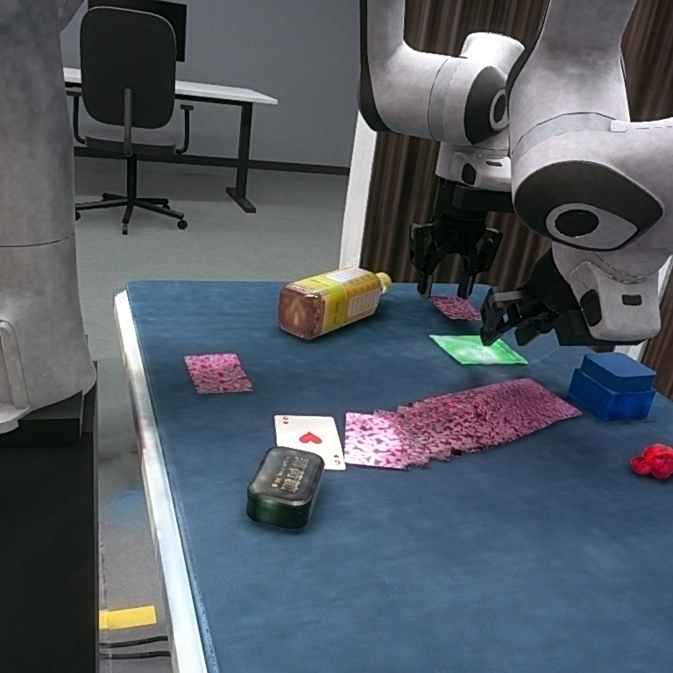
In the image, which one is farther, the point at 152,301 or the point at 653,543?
the point at 152,301

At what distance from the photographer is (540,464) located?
620mm

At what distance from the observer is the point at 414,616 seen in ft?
1.40

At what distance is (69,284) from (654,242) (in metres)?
0.49

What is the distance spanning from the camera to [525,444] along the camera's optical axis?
64.9 centimetres

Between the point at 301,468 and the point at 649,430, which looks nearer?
the point at 301,468

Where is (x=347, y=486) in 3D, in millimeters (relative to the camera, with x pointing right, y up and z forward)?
(9, -123, 547)

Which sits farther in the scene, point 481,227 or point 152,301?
point 481,227

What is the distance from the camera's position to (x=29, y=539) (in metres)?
0.60

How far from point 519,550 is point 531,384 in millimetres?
306

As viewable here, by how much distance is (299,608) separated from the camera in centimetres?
42.1

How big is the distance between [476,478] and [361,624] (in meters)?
0.21

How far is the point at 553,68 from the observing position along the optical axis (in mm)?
541

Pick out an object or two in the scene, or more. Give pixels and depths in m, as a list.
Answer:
- blue block (601, 387): 0.716 m
- pink card (215, 378): 0.690 m
- black tin (283, 498): 0.481 m
- yellow tea bottle (315, 307): 0.790 m
- green packet (470, 353): 0.830 m

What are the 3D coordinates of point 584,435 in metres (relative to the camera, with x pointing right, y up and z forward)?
(0.252, -0.101, 0.682)

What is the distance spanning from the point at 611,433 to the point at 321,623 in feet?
1.36

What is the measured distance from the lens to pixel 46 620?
64.2cm

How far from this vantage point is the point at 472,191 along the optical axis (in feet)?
2.72
